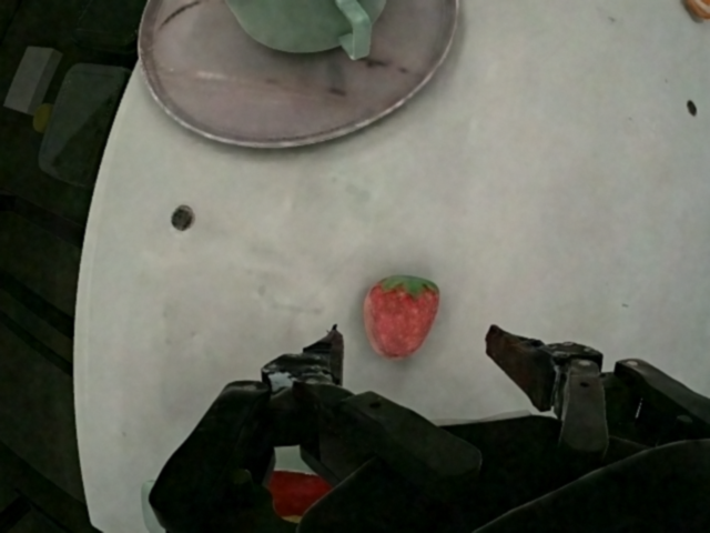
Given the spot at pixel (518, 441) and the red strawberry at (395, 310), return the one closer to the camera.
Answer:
The spot at pixel (518, 441).
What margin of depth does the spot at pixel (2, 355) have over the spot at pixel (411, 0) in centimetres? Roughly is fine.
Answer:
Roughly 66 centimetres.
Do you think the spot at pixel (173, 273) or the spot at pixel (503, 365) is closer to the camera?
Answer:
The spot at pixel (503, 365).
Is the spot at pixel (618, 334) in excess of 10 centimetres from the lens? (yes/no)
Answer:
Yes.
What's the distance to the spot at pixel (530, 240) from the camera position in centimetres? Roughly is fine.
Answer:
Roughly 25 centimetres.
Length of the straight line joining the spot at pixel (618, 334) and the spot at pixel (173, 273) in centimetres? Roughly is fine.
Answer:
Roughly 40 centimetres.
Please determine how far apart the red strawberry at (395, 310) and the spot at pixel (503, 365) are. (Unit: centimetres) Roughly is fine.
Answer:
Roughly 8 centimetres.
